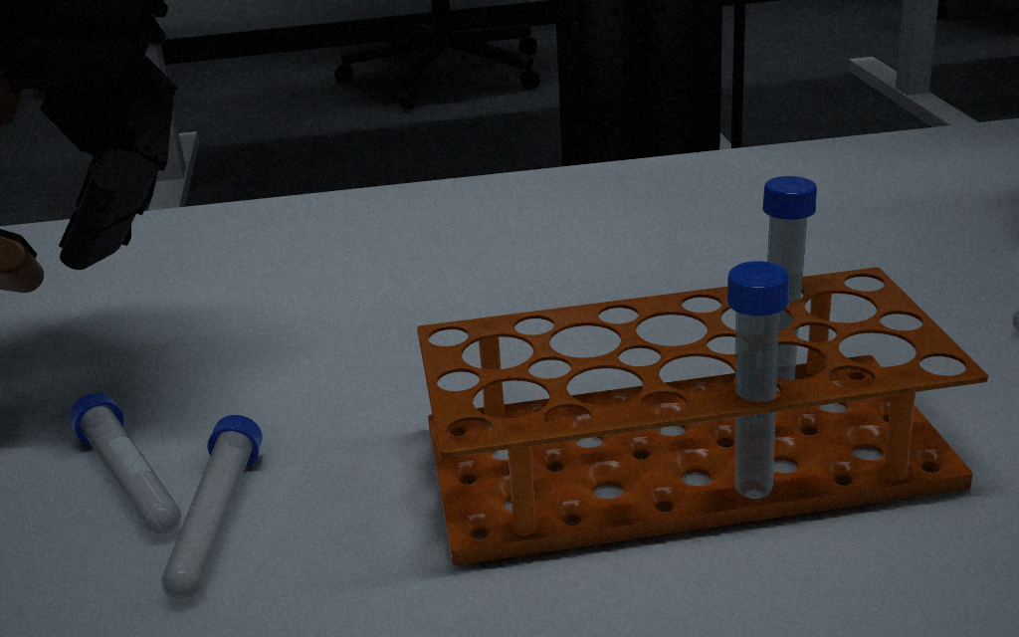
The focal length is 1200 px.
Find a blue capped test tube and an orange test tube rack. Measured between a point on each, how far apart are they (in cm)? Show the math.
Blue capped test tube: pixel (751, 382), depth ≈ 44.2 cm
Orange test tube rack: pixel (640, 410), depth ≈ 44.5 cm
Offset across the image ≈ 4.2 cm
Depth offset = 44.5 − 44.2 = 0.3 cm
Distance = √(offset across the image² + depth offset²) = √(4.2² + 0.3²) = 4.2 cm
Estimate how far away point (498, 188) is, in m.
0.792
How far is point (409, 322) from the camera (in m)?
0.632
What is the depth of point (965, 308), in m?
0.607
